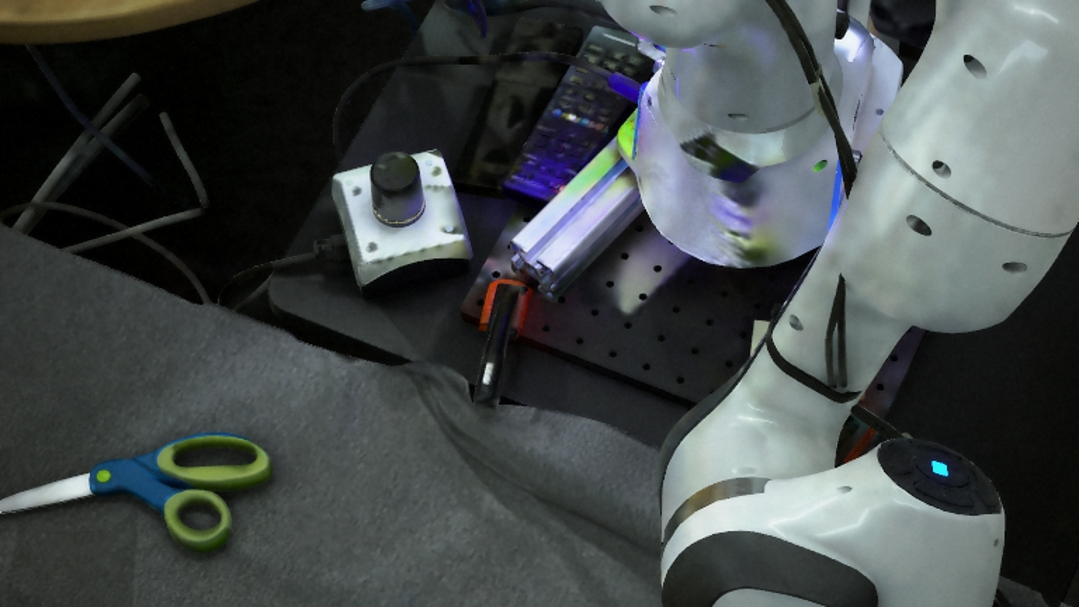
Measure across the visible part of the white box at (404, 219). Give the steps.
Real size ≈ 10.7 cm
Edges: (314, 243), (459, 205)
Apparent size = sqrt((459 - 314)^2 + (243 - 205)^2) = 150 px
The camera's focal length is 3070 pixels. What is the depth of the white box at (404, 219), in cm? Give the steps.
Distance from the camera = focal length * real size / apparent size = 3070 * 10.7 / 150 = 219.0 cm
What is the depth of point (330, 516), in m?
2.084
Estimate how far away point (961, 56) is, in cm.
147.8
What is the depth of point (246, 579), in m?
2.062
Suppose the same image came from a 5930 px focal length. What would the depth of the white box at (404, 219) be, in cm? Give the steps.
Distance from the camera = focal length * real size / apparent size = 5930 * 10.7 / 150 = 423.0 cm
